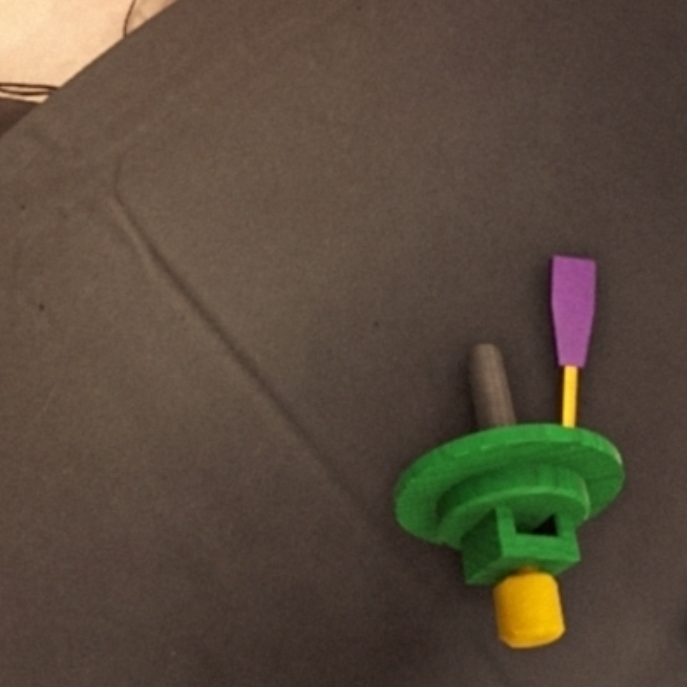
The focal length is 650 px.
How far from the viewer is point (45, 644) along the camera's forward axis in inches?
8.51

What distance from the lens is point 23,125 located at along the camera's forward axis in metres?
0.259

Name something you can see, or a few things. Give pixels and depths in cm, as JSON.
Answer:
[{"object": "green stepped disc", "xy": [449, 499], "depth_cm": 17.4}]

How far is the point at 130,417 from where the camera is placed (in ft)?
0.755

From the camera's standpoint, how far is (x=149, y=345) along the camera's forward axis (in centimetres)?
23.5

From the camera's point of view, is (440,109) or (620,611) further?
(440,109)

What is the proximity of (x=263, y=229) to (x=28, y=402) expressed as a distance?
113 millimetres

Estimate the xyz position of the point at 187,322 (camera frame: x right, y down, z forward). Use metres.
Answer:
(-0.057, -0.009, 0.235)

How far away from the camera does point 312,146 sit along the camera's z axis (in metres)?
0.245

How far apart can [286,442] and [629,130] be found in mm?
184

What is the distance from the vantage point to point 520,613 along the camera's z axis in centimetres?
15.4

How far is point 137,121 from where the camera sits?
253mm

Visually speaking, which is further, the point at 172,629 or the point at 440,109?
the point at 440,109

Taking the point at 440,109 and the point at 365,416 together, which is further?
the point at 440,109

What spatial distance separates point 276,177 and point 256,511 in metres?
0.124

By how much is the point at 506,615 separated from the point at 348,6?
9.62 inches

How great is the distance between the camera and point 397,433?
0.223 metres

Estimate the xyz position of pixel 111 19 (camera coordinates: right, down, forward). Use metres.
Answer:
(-0.546, -0.787, 1.364)
